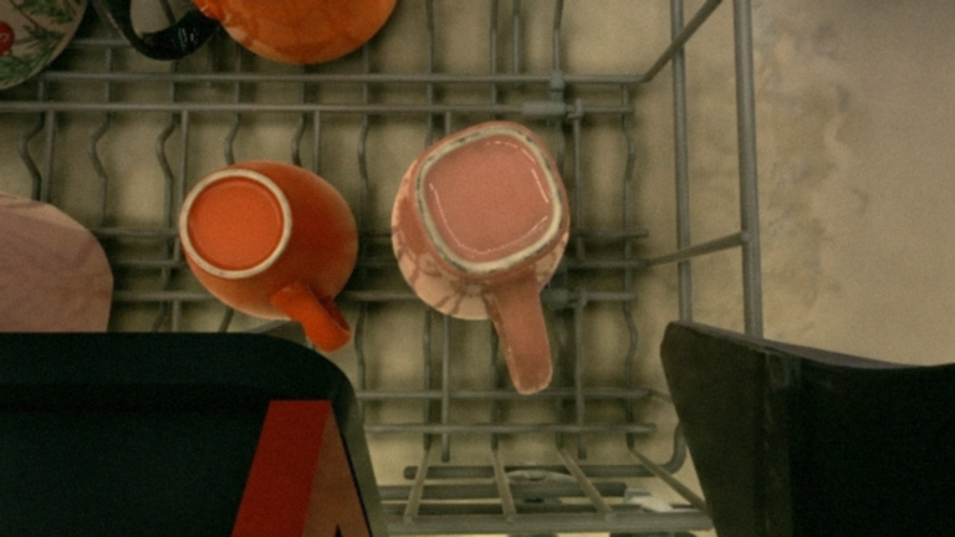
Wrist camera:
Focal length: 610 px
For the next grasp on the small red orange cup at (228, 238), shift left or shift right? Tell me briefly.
Should be left.
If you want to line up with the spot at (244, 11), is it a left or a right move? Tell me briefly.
Looks like left.
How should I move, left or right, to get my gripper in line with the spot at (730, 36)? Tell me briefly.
Going by the photo, right.
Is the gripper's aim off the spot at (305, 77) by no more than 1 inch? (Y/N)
N
